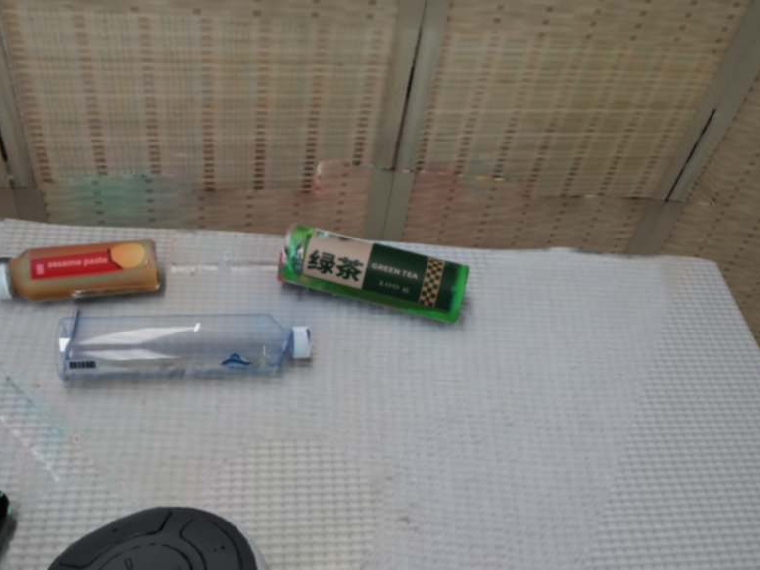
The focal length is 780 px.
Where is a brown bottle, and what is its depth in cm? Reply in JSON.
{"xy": [43, 284], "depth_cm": 75.8}
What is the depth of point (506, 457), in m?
0.759
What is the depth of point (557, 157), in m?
1.129
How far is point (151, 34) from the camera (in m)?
0.843
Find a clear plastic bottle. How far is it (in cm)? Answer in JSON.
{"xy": [78, 338], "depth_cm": 70.2}
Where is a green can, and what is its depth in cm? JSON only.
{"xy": [409, 294], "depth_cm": 81.7}
